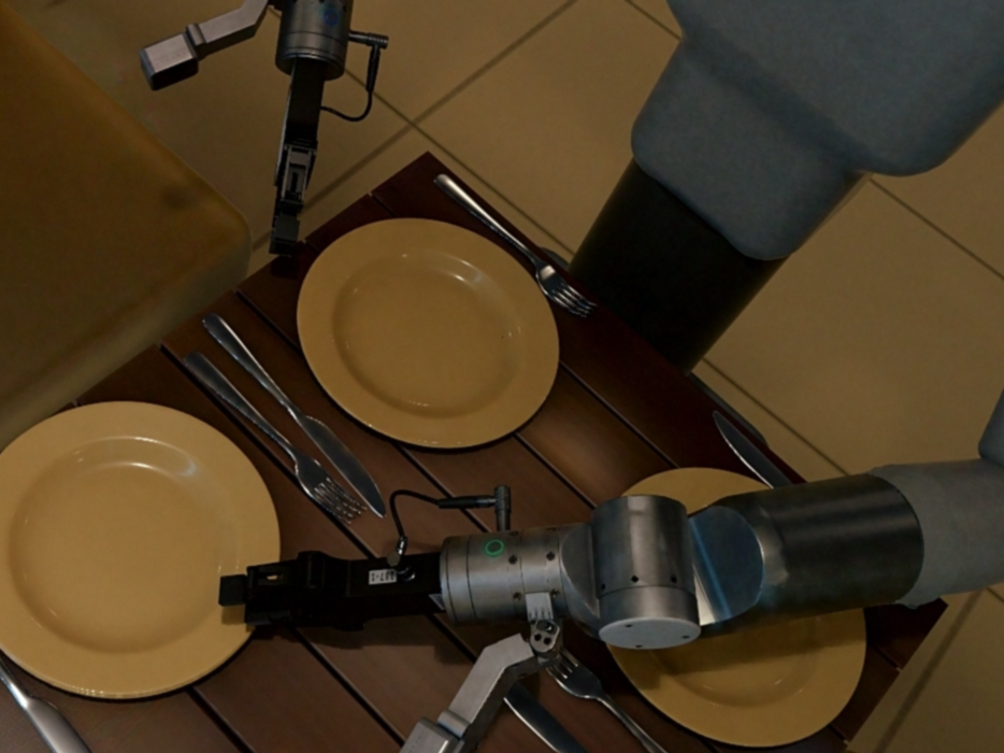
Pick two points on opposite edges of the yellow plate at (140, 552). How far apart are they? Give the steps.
Real size ≈ 22.4 cm
Opposite edges: (67, 687), (169, 407)
Size in the image = sqrt((169 - 67)^2 + (687 - 407)^2) = 298 px
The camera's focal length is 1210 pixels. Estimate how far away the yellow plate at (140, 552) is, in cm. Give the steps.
Distance = focal length * real size / size in the image = 1210 * 22.4 / 298 = 91.0 cm
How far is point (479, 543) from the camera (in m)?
0.74
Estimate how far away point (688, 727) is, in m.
0.89
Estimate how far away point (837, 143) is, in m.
0.88
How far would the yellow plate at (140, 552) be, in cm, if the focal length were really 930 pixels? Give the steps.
Distance = focal length * real size / size in the image = 930 * 22.4 / 298 = 69.9 cm
